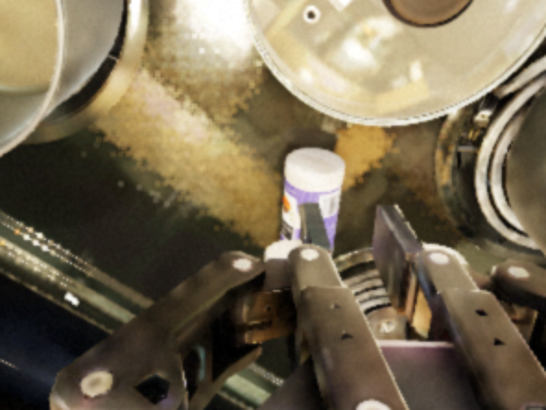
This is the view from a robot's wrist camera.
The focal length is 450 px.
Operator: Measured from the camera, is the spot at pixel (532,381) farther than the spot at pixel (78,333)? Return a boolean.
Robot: false
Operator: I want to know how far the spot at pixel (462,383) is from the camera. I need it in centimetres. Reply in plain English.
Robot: Depth: 8.8cm.
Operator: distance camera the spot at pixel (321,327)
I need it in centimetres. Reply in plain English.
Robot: About 9.0cm.
